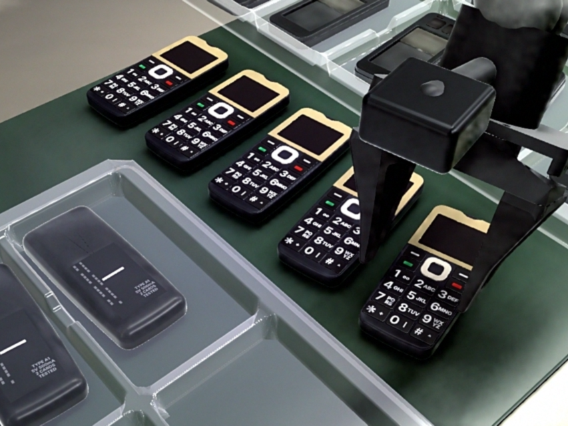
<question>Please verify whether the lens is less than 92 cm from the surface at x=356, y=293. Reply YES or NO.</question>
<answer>YES.</answer>
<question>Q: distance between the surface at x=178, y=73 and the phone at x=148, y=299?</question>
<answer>The distance is about 22.1 cm.</answer>
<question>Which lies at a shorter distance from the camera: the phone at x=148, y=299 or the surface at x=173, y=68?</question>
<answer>Going with the phone at x=148, y=299.</answer>
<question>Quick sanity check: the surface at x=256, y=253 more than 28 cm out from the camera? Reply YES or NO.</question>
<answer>YES.</answer>
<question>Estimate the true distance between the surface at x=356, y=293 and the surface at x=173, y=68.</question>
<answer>roughly 24.5 cm</answer>
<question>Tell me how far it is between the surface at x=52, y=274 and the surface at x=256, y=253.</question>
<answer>My estimate is 12.0 cm.</answer>
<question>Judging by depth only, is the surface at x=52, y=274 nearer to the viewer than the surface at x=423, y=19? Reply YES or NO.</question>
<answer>YES.</answer>
